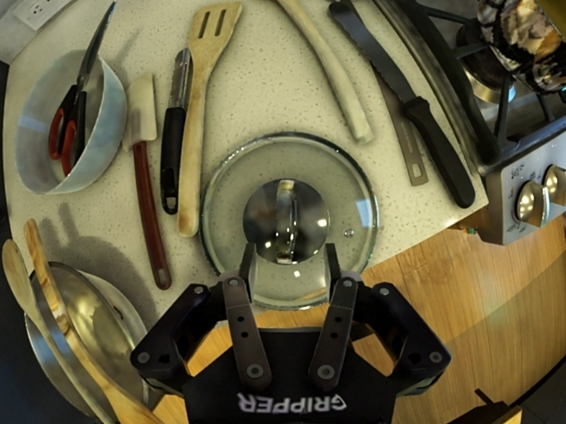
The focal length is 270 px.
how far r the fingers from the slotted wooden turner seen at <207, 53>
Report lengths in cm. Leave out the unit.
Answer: 23.2
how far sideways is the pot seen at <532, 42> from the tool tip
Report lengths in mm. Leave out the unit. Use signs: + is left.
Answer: -243
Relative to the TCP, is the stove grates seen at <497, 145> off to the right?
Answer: Yep.
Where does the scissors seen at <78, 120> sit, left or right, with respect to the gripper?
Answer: left
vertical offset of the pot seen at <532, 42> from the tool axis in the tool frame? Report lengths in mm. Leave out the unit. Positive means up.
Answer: 193
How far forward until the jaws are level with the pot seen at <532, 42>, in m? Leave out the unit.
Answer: 0.062
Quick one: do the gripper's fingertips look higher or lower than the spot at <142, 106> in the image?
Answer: Lower.
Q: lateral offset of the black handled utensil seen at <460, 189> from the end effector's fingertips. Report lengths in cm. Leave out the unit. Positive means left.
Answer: -17.7
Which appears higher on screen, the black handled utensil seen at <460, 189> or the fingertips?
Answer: The black handled utensil seen at <460, 189>.
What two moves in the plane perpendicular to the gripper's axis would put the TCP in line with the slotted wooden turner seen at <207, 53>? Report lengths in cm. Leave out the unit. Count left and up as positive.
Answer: [9.4, 15.3]
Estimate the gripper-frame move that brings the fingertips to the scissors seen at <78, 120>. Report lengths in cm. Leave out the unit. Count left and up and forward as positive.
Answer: [23.9, 10.3, 8.7]
